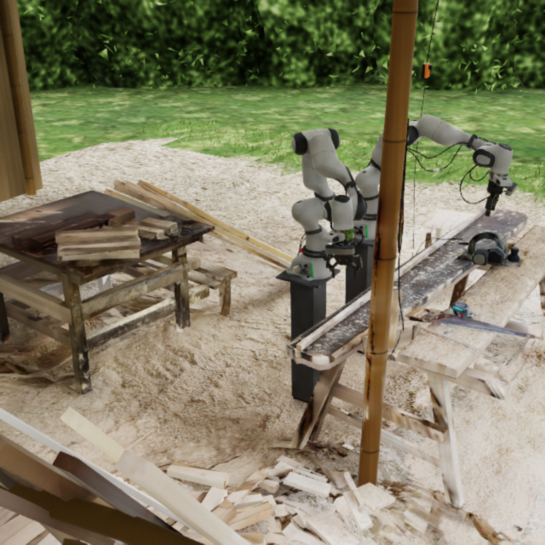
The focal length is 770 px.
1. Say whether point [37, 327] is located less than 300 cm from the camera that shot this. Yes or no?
no
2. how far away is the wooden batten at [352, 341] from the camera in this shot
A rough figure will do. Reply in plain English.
Looks like 312 cm.
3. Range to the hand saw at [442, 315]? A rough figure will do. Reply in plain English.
That's 332 cm.
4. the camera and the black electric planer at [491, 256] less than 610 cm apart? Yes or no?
yes
